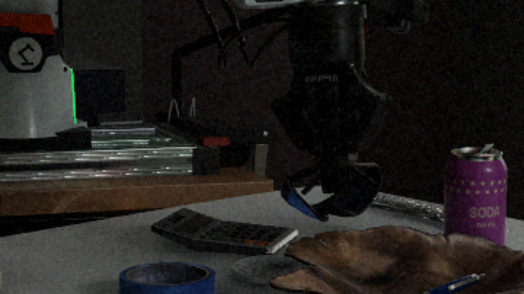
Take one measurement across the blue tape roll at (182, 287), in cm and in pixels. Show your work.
Real size ≈ 9.0 cm
Edges: (119, 286), (215, 286)
Apparent size = 215 - 119 = 96 px
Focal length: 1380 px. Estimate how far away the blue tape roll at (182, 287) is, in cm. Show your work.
Depth = focal length * real size / apparent size = 1380 * 9.0 / 96 = 129.4 cm
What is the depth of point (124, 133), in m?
2.03
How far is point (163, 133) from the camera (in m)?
2.02
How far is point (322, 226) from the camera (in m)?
1.66
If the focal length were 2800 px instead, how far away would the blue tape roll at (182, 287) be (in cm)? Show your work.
Depth = focal length * real size / apparent size = 2800 * 9.0 / 96 = 262.5 cm
